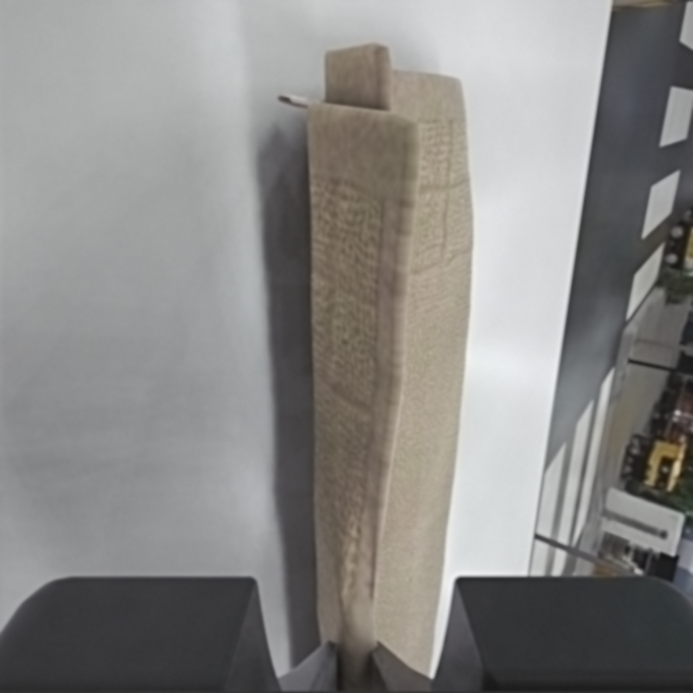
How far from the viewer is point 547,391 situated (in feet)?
1.665

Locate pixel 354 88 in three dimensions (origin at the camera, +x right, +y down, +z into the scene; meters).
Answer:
(0.002, -0.055, 0.116)

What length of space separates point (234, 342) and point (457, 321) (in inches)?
4.48

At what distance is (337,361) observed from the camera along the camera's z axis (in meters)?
0.140

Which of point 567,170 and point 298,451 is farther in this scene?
point 567,170

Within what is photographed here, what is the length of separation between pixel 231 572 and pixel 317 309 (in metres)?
0.109

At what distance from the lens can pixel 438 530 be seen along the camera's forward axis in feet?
0.981

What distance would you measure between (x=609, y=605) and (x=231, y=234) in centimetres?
13.9

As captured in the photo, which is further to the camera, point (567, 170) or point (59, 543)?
point (567, 170)

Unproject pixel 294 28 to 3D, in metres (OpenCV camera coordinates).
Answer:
(-0.016, -0.094, 0.163)

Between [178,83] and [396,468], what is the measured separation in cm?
17.0

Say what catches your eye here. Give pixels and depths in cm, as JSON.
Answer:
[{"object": "long tan towel", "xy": [399, 297], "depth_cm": 11.3}]

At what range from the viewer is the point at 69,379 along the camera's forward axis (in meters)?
0.130

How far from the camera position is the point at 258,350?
18.1cm

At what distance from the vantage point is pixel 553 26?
32.6cm

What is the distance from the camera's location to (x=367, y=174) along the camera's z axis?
112mm

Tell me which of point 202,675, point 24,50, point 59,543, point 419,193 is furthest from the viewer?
point 419,193

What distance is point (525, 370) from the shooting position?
43.4 centimetres
